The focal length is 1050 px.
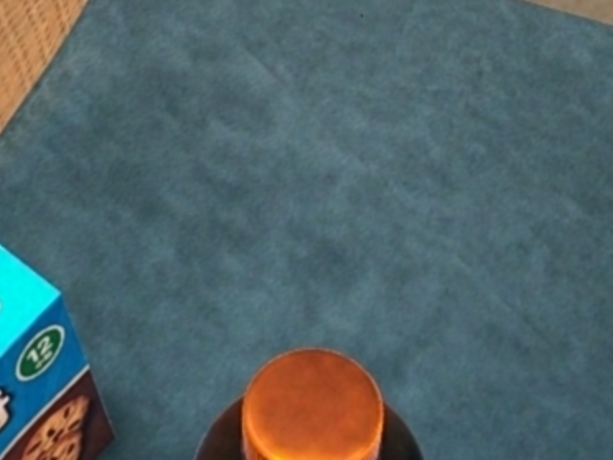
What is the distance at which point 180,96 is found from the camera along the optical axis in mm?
637

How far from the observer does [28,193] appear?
59.6cm

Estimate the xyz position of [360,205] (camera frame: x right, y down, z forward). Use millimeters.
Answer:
(30, -14, 593)

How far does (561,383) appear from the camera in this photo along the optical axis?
53.2 centimetres

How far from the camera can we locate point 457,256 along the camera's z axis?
0.57m

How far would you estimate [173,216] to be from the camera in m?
0.59

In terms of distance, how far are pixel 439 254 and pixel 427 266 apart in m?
0.01

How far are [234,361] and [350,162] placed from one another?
14.3cm

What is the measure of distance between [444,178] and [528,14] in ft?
0.49

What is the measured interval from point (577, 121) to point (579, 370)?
168 mm

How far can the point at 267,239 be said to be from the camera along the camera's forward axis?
1.902 ft

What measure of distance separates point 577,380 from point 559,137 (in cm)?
16.0

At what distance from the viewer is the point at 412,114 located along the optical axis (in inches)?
24.84

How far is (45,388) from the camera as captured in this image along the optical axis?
0.43m

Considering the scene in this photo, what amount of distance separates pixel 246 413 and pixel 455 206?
0.39 metres

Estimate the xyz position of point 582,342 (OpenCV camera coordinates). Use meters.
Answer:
(0.145, 0.059, 0.546)

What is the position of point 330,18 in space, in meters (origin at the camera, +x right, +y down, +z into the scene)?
(0.016, -0.135, 0.675)

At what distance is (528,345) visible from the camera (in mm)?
544
